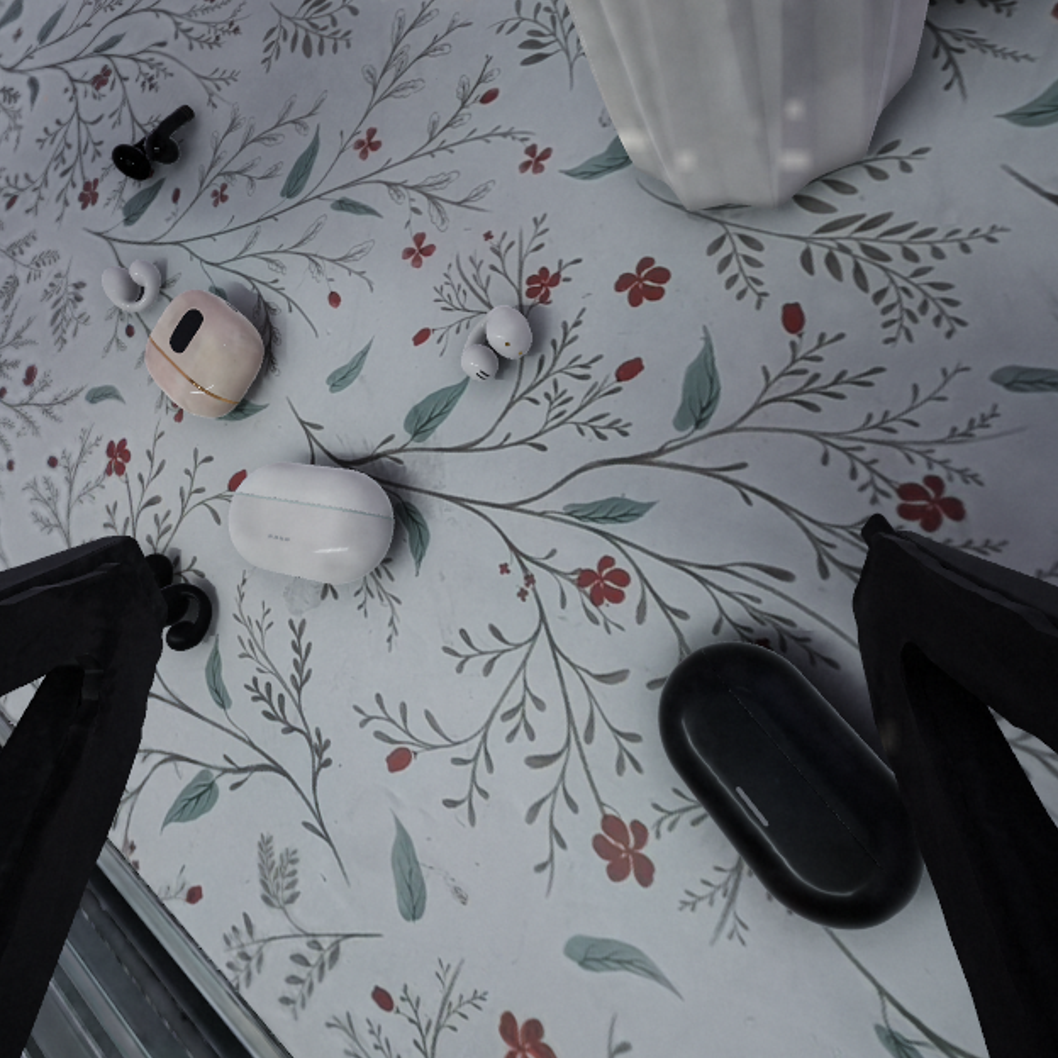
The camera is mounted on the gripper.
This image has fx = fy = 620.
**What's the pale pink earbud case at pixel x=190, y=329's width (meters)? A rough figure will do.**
0.05 m

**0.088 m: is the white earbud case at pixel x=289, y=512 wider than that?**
no

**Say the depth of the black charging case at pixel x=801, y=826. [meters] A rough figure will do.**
0.14 m

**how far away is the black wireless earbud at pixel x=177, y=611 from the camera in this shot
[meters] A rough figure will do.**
0.25 m

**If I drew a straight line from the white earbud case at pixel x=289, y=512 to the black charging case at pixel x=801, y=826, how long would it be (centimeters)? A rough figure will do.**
17 cm

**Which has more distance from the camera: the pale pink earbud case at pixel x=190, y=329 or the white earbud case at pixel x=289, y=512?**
the pale pink earbud case

